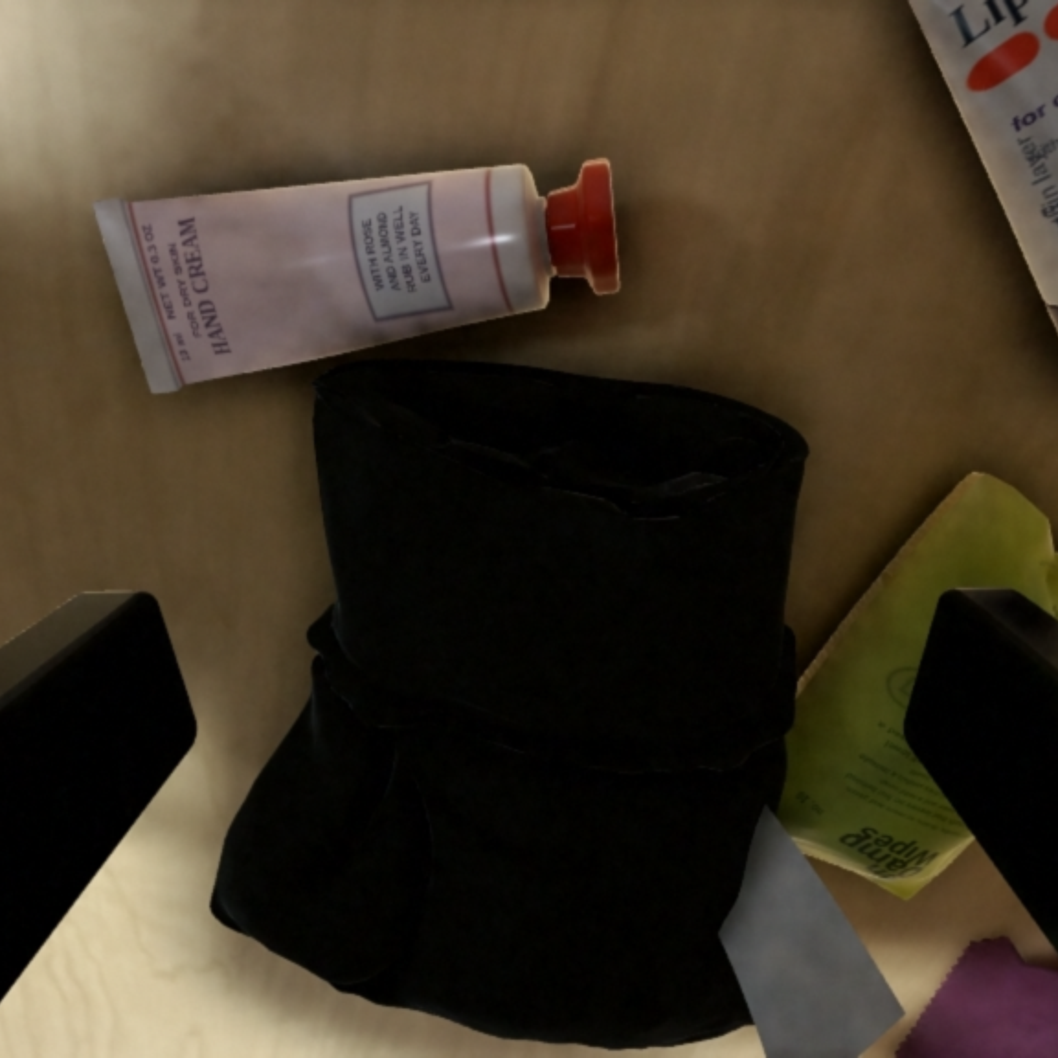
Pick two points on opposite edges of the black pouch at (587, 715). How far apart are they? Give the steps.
Real span ≈ 11.3 cm
Opposite edges: (546, 1042), (631, 380)
Span in pixels = √((631 − 546)² + (1042 − 380)²) = 667 px
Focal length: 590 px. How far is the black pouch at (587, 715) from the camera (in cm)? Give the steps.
Distance from the camera = focal length × real span / span in pixels = 590 × 11.3 / 667 = 10.0 cm
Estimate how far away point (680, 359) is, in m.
0.105
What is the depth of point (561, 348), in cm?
10.4
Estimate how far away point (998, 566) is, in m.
0.106
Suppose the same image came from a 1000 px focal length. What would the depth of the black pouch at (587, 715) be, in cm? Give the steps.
Distance from the camera = focal length × real span / span in pixels = 1000 × 11.3 / 667 = 16.9 cm
